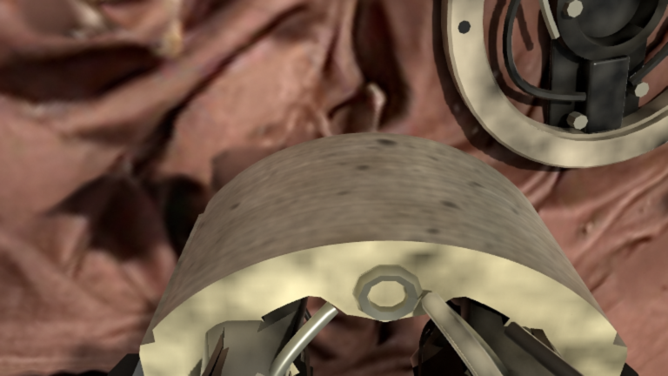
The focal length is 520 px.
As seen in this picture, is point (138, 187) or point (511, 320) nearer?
point (511, 320)

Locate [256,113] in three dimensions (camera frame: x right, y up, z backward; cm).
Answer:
(-2.5, 2.4, -16.5)

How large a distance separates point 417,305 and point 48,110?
13.2cm

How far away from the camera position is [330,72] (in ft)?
0.545

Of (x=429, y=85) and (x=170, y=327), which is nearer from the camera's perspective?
(x=170, y=327)

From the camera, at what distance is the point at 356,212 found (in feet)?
0.260

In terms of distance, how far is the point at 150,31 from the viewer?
15.0 cm

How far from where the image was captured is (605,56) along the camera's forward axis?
6.72 inches

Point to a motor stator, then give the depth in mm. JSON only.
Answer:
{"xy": [231, 274], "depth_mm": 75}

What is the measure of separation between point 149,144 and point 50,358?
0.095 m

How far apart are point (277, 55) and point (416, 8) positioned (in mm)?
46

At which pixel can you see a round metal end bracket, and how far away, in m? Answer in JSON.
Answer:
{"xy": [581, 50], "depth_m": 0.169}

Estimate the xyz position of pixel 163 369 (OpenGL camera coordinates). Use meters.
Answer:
(-0.028, -0.030, -0.084)

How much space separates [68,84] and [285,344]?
0.120 meters

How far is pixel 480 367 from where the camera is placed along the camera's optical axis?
0.063 meters

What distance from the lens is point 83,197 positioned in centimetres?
17.4

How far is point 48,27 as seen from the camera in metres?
0.144

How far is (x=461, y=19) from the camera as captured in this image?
0.155 meters

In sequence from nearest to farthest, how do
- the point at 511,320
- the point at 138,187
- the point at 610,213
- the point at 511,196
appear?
the point at 511,320, the point at 511,196, the point at 138,187, the point at 610,213
